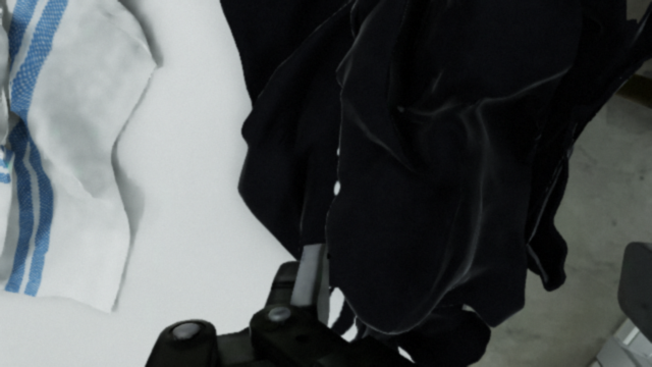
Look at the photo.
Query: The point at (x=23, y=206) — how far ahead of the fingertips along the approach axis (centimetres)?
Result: 19.1 cm
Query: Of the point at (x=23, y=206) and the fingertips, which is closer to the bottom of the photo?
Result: the fingertips
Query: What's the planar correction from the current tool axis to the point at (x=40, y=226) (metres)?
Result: 0.273 m left and 0.079 m down
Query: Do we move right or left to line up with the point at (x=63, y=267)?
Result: left
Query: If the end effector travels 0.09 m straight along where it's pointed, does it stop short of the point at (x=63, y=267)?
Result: yes
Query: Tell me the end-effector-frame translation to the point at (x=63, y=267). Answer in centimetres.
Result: 26.0 cm left, 11.3 cm down and 20.2 cm forward
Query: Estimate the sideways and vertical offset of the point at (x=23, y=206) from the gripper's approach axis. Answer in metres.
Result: 0.276 m left and 0.058 m down
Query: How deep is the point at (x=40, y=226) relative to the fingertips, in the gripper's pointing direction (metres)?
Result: 0.201 m
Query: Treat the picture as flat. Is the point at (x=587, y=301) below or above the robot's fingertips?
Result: below
